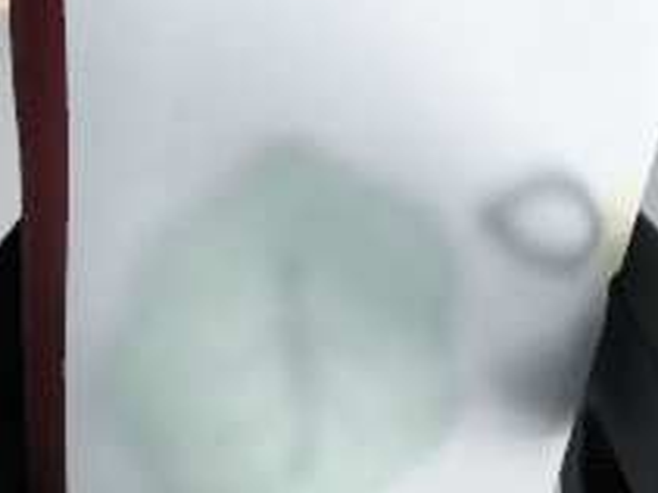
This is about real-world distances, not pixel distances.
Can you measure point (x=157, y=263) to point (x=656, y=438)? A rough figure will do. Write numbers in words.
three centimetres

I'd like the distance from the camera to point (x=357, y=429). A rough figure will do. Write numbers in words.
ten centimetres

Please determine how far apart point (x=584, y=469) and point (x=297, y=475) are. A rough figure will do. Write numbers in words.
three centimetres

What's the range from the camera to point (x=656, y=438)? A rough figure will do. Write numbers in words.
ten centimetres

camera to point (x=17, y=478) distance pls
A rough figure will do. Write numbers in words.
nine centimetres

